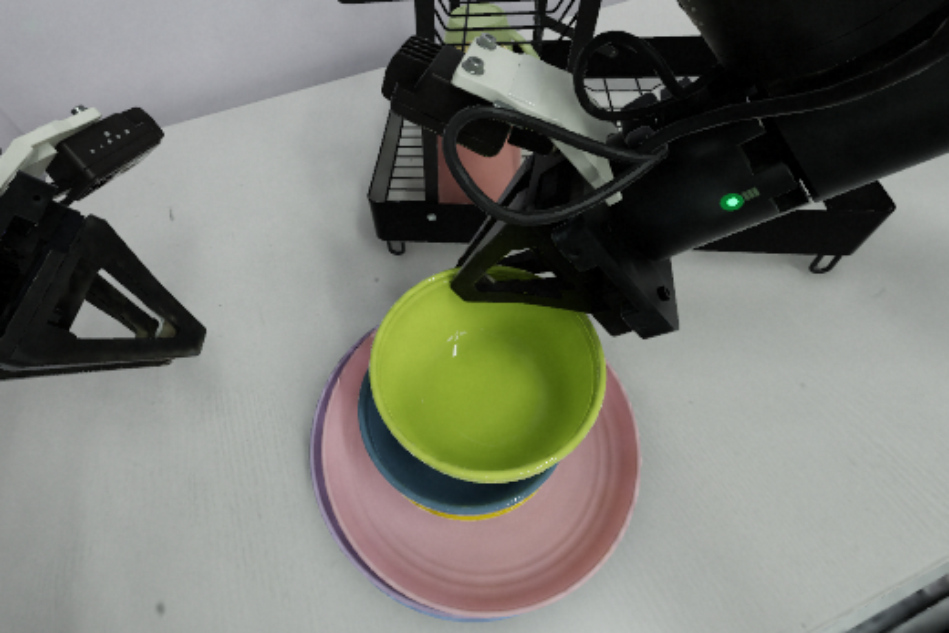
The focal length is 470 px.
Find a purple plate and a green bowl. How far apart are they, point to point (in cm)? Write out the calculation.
Purple plate: pixel (344, 542), depth: about 27.5 cm
Green bowl: pixel (440, 358), depth: about 28.2 cm
Gap across the image: about 12.0 cm
Depth gap = 28.2 - 27.5 = 0.7 cm
Straight-line distance = sqrt(gap across the image^2 + depth gap^2) = sqrt(12.0^2 + 0.7^2) = 12.0 cm
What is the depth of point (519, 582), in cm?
26.3
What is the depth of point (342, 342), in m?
0.405
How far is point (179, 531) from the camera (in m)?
0.322
